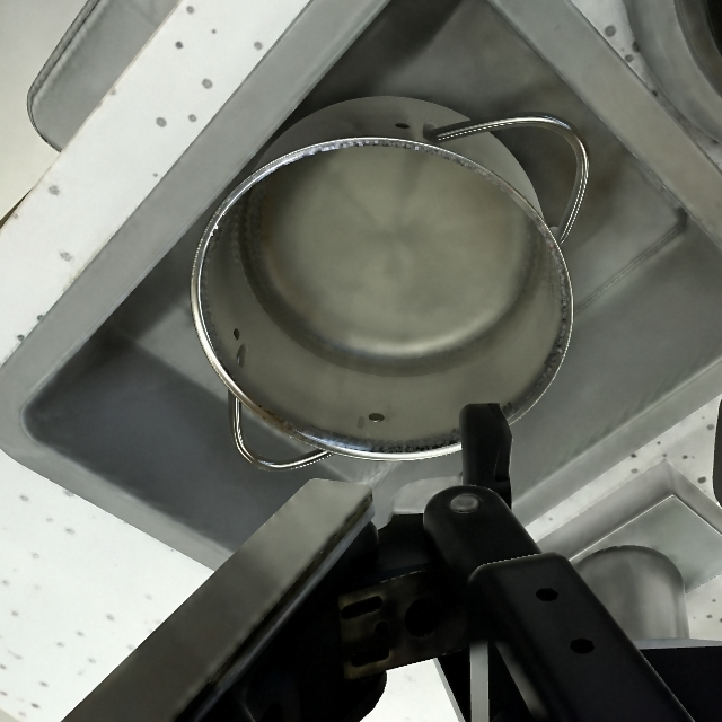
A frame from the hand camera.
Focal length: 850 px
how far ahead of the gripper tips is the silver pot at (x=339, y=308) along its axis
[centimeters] 19.4 centimeters
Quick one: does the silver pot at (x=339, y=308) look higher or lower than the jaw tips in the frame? higher
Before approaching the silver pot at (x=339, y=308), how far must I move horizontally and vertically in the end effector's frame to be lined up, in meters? 0.079 meters to the left and 0.031 meters down
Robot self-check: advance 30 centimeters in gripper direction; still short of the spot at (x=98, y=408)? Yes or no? no
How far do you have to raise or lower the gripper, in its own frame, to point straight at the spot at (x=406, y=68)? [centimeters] 6.6 centimeters up
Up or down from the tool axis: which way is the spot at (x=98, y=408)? down
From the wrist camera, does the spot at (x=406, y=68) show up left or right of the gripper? left
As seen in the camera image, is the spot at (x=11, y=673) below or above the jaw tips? below
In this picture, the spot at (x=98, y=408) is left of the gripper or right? left
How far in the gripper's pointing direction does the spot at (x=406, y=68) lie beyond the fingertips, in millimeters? 169 millimeters
